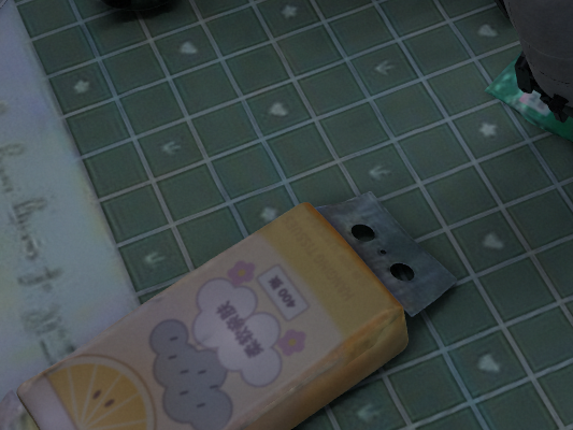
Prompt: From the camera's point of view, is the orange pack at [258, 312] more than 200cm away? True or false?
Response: false

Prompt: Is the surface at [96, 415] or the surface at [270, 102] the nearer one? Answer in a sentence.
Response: In the depth comparison of the surface at [96, 415] and the surface at [270, 102], the closer one is the surface at [96, 415].

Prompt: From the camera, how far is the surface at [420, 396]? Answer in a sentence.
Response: The surface at [420, 396] lies at roughly 105.6cm from the camera.

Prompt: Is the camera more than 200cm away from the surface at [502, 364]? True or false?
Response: false

